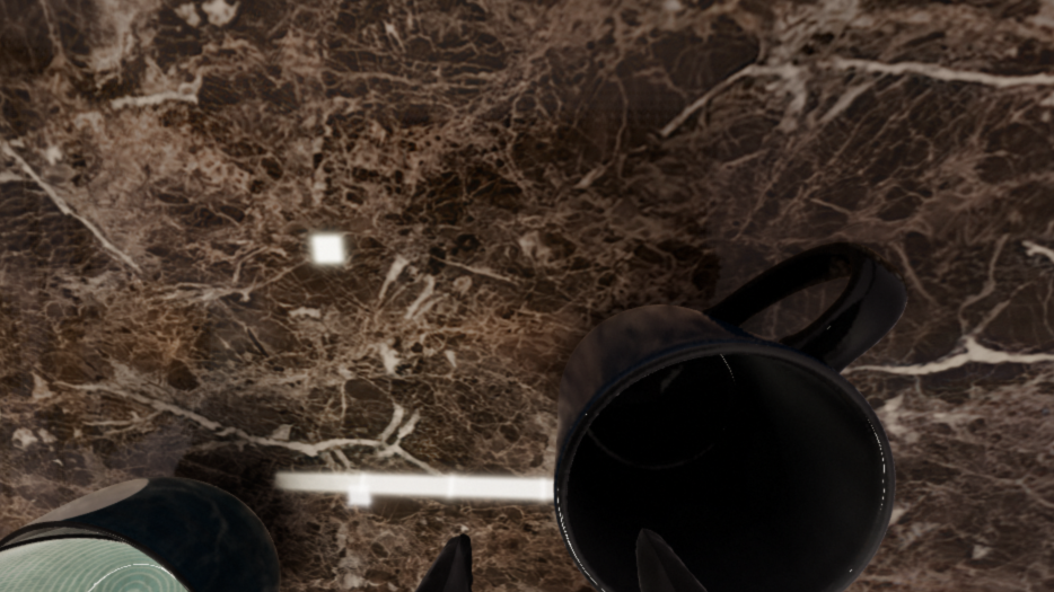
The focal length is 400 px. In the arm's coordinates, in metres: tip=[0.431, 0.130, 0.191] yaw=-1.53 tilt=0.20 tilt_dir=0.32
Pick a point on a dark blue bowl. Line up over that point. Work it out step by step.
Dark blue bowl: at (198, 523)
Going straight down, the gripper lands at: (553, 396)
Error right in the picture ≈ -0.158 m
Error up in the picture ≈ -0.040 m
Picture right, in the arm's axes = (cos(yaw), sin(yaw)) = (cos(-1.53), sin(-1.53)) = (0.041, -0.999)
Picture up, in the arm's axes = (-sin(yaw), cos(yaw)) = (0.999, 0.041)
Move = error right × picture right + error up × picture up = -0.158 × (0.041, -0.999) + (-0.040) × (0.999, 0.041) = (-0.046, 0.156) m
Goal = tip + move = (0.431, 0.130) + (-0.046, 0.156) = (0.385, 0.286) m
Distance to move = √((-0.046)² + 0.156²) = 0.163 m
Lined up before the move (within 0.02 m)? 0.163 ≥ 0.02, so no
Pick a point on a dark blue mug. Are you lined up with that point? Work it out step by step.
Dark blue mug: at (721, 462)
Going straight down, the gripper lands at: (553, 396)
Error right in the picture ≈ 0.074 m
Error up in the picture ≈ -0.026 m
Picture right, in the arm's axes = (cos(yaw), sin(yaw)) = (cos(-1.53), sin(-1.53)) = (0.041, -0.999)
Picture up, in the arm's axes = (-sin(yaw), cos(yaw)) = (0.999, 0.041)
Move = error right × picture right + error up × picture up = 0.074 × (0.041, -0.999) + (-0.026) × (0.999, 0.041) = (-0.023, -0.075) m
Goal = tip + move = (0.431, 0.130) + (-0.023, -0.075) = (0.408, 0.055) m
Distance to move = √((-0.023)² + (-0.075)²) = 0.078 m
Lined up (within 0.02 m)? 0.078 ≥ 0.02, so no
